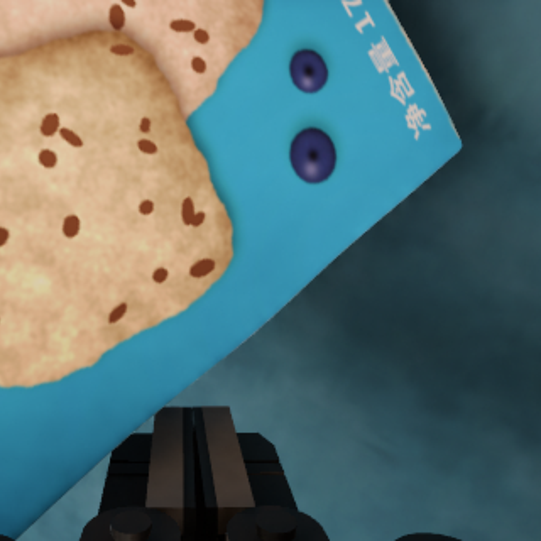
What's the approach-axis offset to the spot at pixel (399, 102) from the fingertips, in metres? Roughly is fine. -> Still 0.02 m.
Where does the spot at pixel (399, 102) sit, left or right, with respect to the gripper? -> It's right for the spot at pixel (399, 102).
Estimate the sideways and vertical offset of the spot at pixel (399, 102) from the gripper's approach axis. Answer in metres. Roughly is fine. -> The gripper should go 0.04 m right and 0.06 m up.
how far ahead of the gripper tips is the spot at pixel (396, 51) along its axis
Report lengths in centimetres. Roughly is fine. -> About 2 cm, forward only.
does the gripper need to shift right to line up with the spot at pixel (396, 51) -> Yes.
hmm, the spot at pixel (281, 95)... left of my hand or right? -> Right, no doubt.
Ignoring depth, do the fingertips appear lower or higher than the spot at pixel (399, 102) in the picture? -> In the picture, the fingertips appear lower than the spot at pixel (399, 102).
